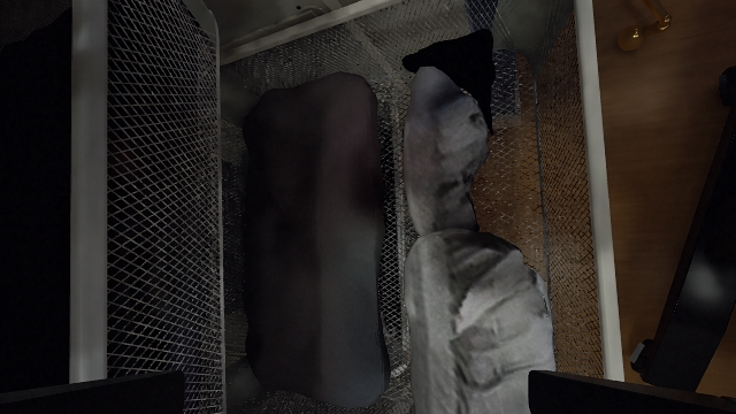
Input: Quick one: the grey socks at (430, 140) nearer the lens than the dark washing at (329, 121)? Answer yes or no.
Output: yes
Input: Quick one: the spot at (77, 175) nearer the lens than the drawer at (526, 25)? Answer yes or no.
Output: yes
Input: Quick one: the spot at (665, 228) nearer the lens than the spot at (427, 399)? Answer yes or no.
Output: no
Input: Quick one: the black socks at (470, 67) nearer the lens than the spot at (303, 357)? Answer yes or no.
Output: yes
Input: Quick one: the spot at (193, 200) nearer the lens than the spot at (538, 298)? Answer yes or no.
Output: yes
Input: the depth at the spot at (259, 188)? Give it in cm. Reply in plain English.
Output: About 40.4 cm from the camera.
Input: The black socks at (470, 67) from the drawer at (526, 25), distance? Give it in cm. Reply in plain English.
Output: About 6.0 cm apart.
